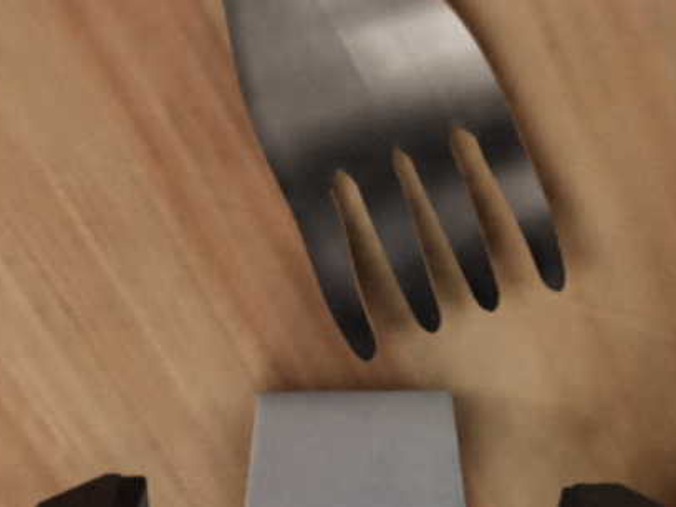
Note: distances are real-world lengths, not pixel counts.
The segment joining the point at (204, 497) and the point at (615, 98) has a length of 2.9 in.
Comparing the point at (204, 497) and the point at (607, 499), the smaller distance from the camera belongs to the point at (607, 499).
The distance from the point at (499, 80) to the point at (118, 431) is 2.6 in.
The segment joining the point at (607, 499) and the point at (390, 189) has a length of 1.6 in.
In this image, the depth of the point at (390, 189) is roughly 5.2 in.
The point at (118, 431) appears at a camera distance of 6.0 in.
